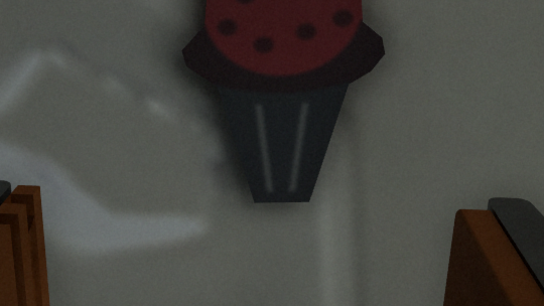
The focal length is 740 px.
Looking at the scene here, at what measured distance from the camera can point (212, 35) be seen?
0.313 feet

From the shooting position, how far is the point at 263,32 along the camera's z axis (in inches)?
3.74

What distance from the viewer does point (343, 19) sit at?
0.309 ft

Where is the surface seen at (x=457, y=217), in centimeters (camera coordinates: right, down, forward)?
(1.7, 0.6, 6.8)

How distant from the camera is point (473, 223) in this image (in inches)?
2.56

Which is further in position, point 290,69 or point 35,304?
point 290,69

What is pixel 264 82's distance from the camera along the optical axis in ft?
0.320

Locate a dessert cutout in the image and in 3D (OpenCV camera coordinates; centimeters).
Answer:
[283, 46], at (0.2, -1.4, 9.6)

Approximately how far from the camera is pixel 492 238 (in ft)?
0.205

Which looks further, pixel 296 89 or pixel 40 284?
pixel 296 89

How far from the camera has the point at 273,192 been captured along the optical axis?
10.3 centimetres

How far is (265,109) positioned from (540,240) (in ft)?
0.151

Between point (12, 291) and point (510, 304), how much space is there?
39 mm

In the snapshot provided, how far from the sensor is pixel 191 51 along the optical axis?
0.315 ft

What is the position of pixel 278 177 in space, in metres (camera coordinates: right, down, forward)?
(0.001, 0.003, 0.102)

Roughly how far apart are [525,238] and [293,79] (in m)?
0.043

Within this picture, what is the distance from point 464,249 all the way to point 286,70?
0.132ft
